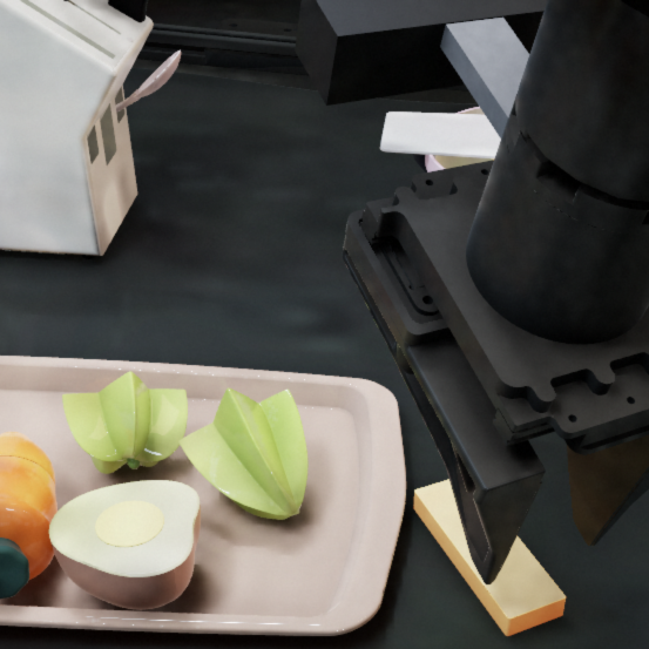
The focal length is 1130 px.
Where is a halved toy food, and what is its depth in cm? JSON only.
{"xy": [141, 545], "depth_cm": 38.1}
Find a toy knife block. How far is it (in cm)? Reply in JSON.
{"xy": [46, 173], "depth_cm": 54.7}
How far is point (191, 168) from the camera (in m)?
0.669
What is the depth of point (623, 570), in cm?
43.3
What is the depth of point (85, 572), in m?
0.376
